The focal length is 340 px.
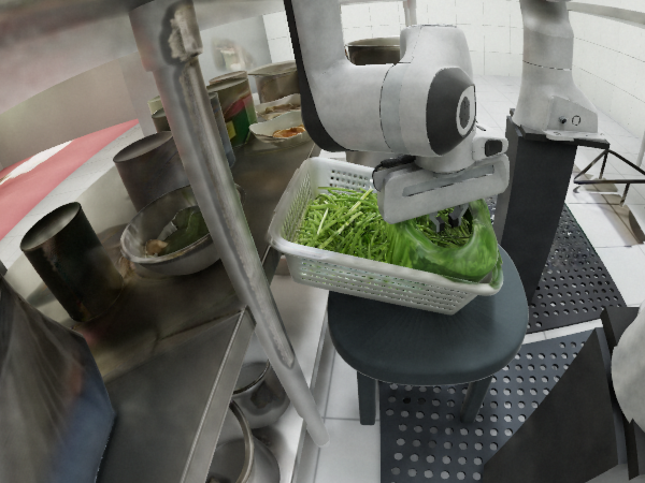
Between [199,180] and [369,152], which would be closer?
[199,180]

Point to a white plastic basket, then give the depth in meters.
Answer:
(302, 177), 0.567 meters

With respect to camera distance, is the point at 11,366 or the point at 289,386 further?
the point at 289,386

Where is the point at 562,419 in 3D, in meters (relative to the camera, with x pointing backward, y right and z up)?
(-0.278, 0.267, -0.197)

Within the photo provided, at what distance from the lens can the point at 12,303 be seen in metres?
0.168

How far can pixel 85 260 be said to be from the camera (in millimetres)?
346

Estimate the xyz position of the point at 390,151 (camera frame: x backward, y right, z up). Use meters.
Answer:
(-0.332, 0.069, 0.091)

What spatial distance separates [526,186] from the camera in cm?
66.1

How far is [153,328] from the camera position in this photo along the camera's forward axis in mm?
349

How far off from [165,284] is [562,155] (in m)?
0.773

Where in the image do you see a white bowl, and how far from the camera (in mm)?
(278, 122), 771 mm

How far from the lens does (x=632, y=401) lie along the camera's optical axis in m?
0.167

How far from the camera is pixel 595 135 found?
54.0 cm

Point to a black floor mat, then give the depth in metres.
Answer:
[390,438], 0.665 metres

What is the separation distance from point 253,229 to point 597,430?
0.476 meters

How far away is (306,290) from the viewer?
814mm

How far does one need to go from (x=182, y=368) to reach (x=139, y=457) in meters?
0.101

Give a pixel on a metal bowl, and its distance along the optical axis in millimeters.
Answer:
(200, 255), 368 millimeters

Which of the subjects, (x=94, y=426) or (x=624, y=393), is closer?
(x=624, y=393)

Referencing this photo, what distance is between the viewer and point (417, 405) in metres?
0.718

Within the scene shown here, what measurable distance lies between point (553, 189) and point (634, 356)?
0.573 metres

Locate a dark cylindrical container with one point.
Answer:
[84,255]
